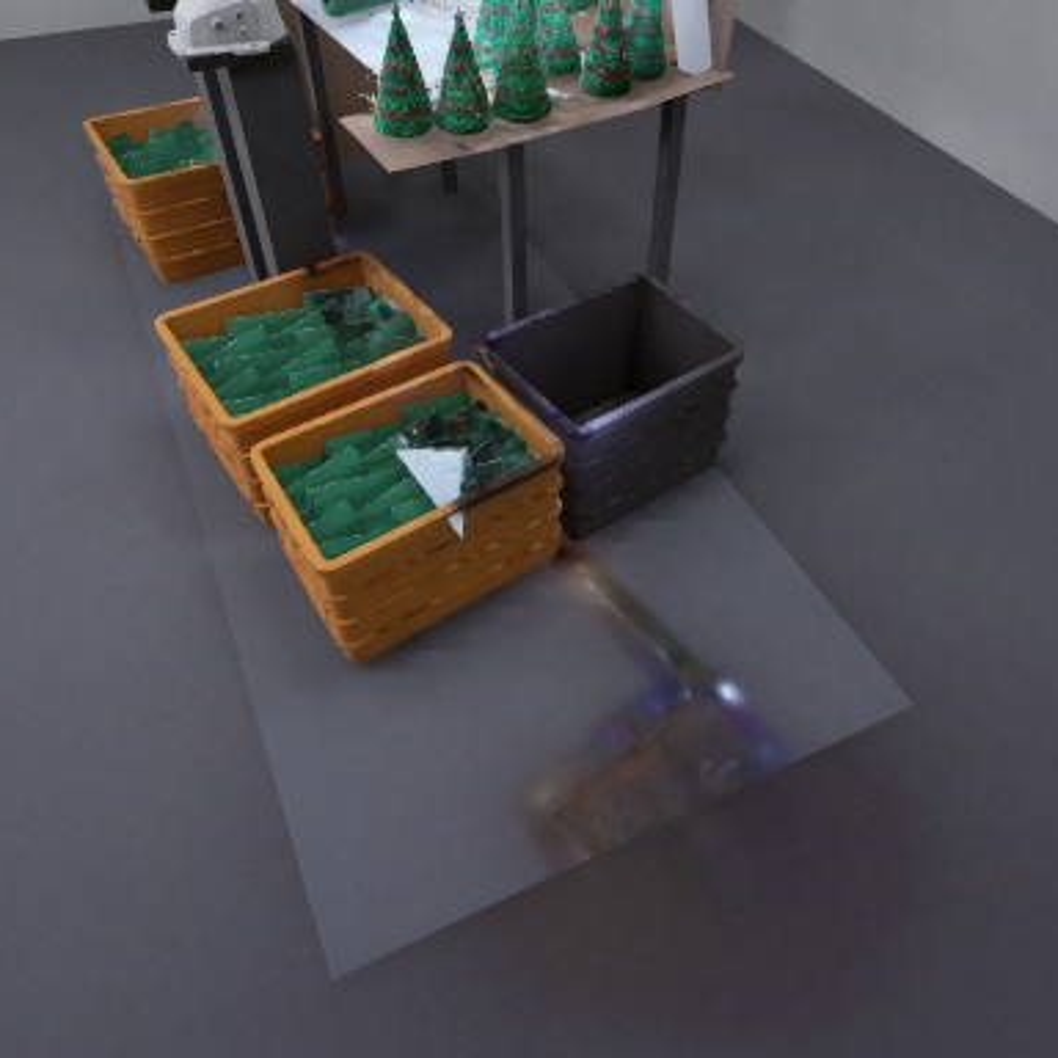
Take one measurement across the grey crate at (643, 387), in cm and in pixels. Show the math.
Physical span ≈ 46.4 cm
Edge pixels: (581, 295), (677, 484)
Span in the image = √((677 − 581)² + (484 − 295)²) = 212 px
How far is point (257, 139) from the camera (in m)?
1.891
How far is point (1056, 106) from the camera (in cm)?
282.1
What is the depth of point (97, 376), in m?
2.282
